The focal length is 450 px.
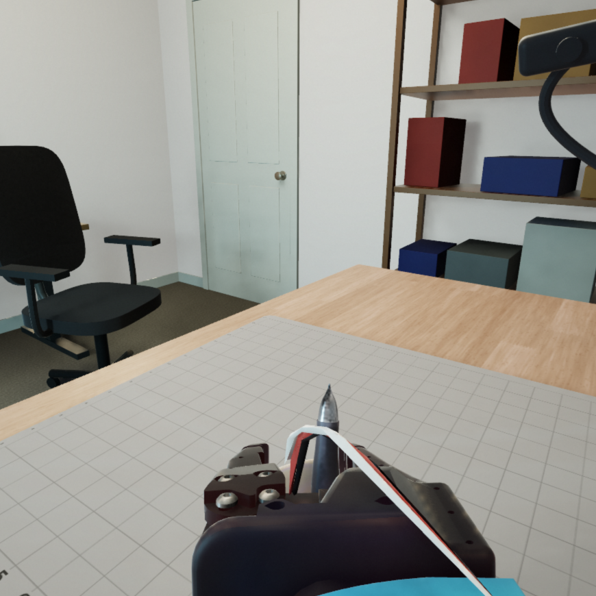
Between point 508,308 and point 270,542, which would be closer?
point 270,542

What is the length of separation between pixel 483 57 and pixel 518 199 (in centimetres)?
57.2

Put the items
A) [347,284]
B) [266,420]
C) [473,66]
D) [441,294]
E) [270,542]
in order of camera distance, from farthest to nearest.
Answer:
[473,66] > [347,284] > [441,294] > [266,420] > [270,542]

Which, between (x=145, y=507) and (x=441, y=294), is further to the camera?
(x=441, y=294)

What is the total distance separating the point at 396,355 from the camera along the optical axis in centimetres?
55.1

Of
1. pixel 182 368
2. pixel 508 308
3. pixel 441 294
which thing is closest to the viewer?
pixel 182 368

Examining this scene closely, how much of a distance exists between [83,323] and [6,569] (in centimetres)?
159.6

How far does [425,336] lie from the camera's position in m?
0.611

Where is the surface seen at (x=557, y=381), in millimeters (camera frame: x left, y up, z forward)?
(-285, -91, 495)

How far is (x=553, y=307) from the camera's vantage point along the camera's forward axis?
71.6 centimetres

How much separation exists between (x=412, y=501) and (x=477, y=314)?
63.3cm

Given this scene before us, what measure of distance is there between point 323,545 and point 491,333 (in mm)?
586

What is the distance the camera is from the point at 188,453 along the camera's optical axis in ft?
1.248

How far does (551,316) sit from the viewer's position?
68.2 centimetres

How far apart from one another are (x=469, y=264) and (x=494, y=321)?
142.0cm

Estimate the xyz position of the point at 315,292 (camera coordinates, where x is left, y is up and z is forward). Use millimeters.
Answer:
(-31, 11, 797)

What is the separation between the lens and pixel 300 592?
96 mm

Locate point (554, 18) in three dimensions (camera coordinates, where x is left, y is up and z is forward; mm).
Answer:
(-924, 1005, 1580)

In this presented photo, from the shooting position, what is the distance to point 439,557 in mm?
96

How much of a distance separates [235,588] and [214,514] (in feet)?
0.051

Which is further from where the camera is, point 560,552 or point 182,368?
point 182,368

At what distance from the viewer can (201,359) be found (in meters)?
0.544

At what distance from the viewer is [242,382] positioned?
1.610 ft
